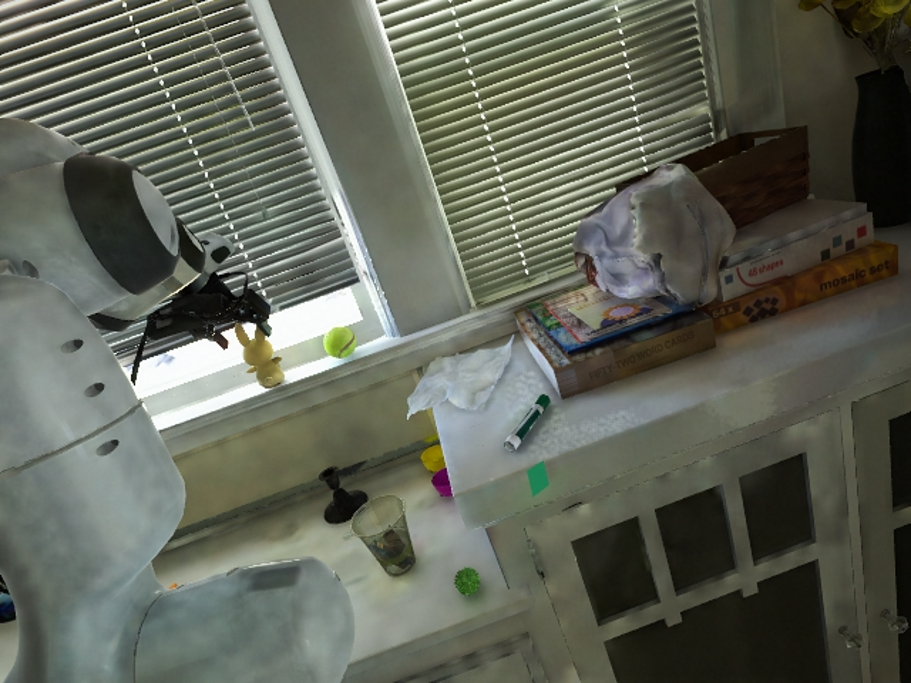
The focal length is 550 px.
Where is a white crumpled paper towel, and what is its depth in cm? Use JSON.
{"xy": [476, 380], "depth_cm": 94.6}
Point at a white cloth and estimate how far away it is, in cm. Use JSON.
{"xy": [682, 208], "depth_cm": 81.4}
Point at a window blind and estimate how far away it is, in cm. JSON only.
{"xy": [283, 177], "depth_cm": 98.3}
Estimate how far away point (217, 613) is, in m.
0.368
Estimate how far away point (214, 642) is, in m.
0.357
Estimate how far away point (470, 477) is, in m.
0.730
